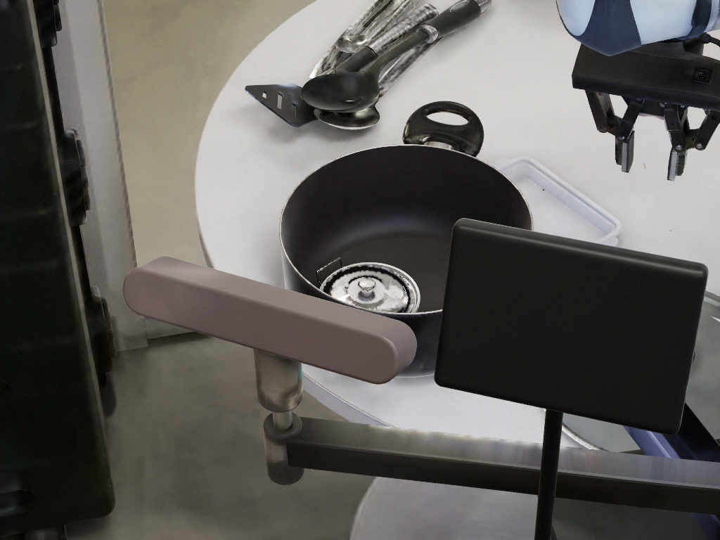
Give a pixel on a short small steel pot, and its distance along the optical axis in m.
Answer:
[416, 291], 1.694 m

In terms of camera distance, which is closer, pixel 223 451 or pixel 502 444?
pixel 502 444

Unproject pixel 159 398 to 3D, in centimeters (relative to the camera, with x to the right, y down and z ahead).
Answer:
(-30.4, 19.5, 263.0)

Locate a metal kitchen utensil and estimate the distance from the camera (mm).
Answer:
(346,46), 2034 mm

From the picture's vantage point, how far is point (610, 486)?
1.033 meters

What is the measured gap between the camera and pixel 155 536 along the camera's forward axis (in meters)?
2.438

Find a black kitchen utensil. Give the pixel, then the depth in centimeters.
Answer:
(349, 83), 198.5 centimeters

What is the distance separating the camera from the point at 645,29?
1368 mm

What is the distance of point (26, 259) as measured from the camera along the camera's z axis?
2059 millimetres

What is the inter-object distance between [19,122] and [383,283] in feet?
1.640

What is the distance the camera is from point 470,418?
64.13 inches

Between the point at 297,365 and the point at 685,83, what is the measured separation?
1.920 ft

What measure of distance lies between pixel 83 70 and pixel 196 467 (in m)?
0.606

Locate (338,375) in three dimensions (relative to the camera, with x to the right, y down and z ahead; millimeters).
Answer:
(-21, 102, 1670)

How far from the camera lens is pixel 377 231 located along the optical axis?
1807 millimetres

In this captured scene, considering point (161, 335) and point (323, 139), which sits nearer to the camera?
point (323, 139)

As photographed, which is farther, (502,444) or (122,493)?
(122,493)

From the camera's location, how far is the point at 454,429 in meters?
1.618

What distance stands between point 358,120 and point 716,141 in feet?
1.315

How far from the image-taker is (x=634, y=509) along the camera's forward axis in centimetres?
142.3
